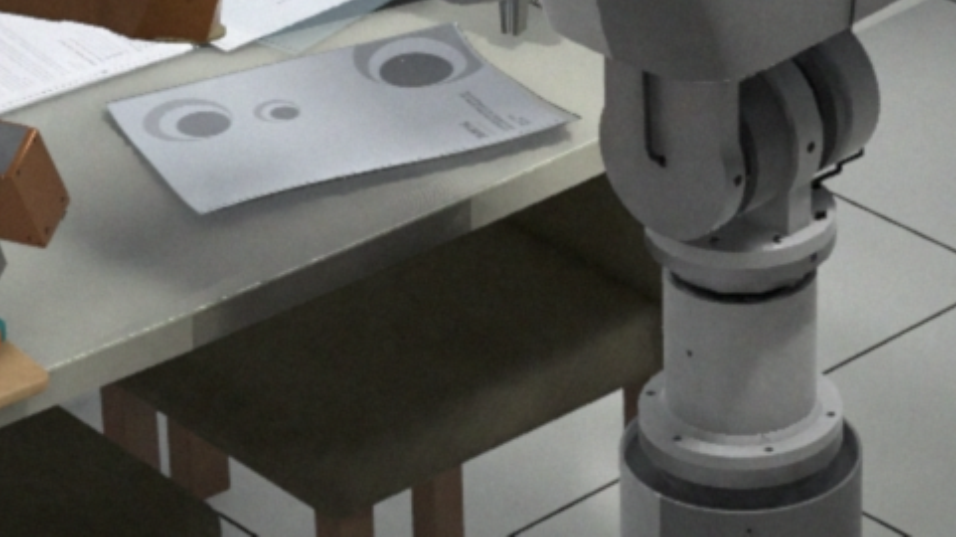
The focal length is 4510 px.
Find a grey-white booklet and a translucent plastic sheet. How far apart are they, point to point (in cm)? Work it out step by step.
Grey-white booklet: pixel (456, 90), depth ~ 350.6 cm
Translucent plastic sheet: pixel (303, 30), depth ~ 361.5 cm
Offset across the image ~ 12.9 cm
Depth offset = 361.5 - 350.6 = 10.9 cm
Distance = sqrt(offset across the image**2 + depth offset**2) = sqrt(12.9**2 + 10.9**2) = 16.9 cm
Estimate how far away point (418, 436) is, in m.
3.62
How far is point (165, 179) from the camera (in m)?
3.39
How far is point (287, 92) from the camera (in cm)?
351.2
